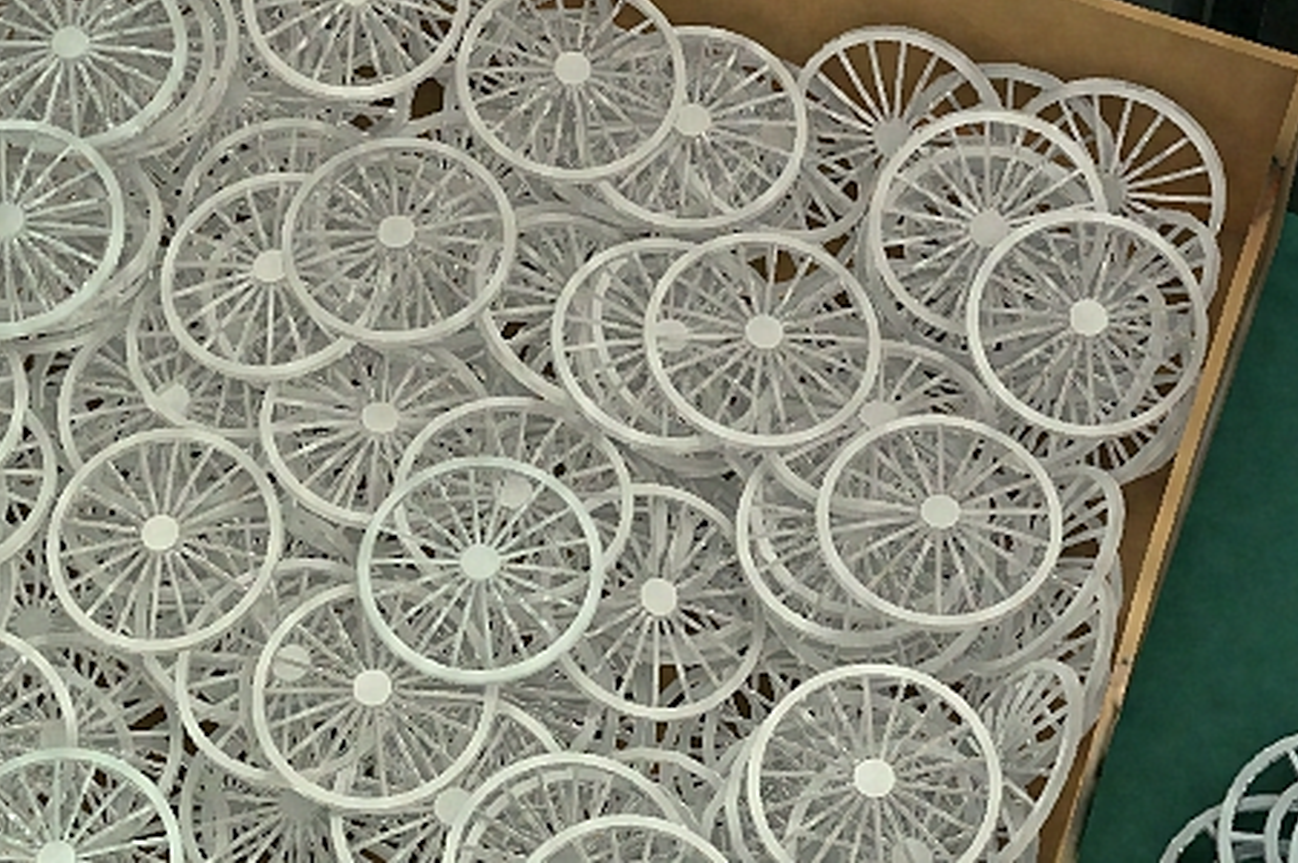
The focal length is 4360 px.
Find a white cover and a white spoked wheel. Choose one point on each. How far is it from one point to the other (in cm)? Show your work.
White cover: at (876, 781), depth ≈ 88.4 cm
White spoked wheel: at (303, 240), depth ≈ 95.8 cm
Gap across the image ≈ 16.1 cm
Depth gap = 95.8 − 88.4 = 7.4 cm
Total distance = √(gap across the image² + depth gap²) = √(16.1² + 7.4²) = 17.7 cm
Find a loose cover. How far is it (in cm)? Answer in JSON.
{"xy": [12, 220], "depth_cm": 95.2}
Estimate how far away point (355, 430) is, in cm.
94.0
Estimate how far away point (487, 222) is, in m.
0.987
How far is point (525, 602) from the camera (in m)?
0.911
